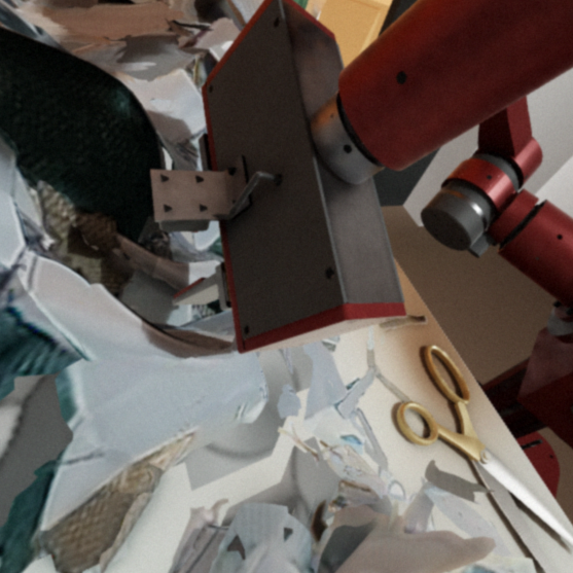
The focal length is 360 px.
- Give the depth of pixel (276, 69) relative to the camera. No need to be exact. Reply in plain English.
- Estimated at 16 cm.
- Give me the difference in range between the scissors at (467, 442) and the brown textured scrap at (104, 533), the first being farther. No need to be exact. Reply in plain English.
- 8 cm.
- depth of the fabric scrap at (101, 235)
No need to be exact. Reply in plain English.
- 24 cm from the camera.
- Identify whichever of pixel (50, 70) and pixel (170, 77) lies farther from the camera. Reply in plain English.
- pixel (170, 77)
- Estimate the extra distance from the camera to pixel (157, 34) compared with pixel (21, 233). No need to be exact. Reply in plain English.
- Approximately 10 cm.
- How far away does pixel (85, 22) sit from the point where this was shot? No need to be exact. Reply in plain English.
- It's roughly 33 cm from the lens.
- How far from the fabric scrap at (101, 235) is pixel (276, 69)? No need to be exact. Reply in plain English.
- The distance is about 15 cm.
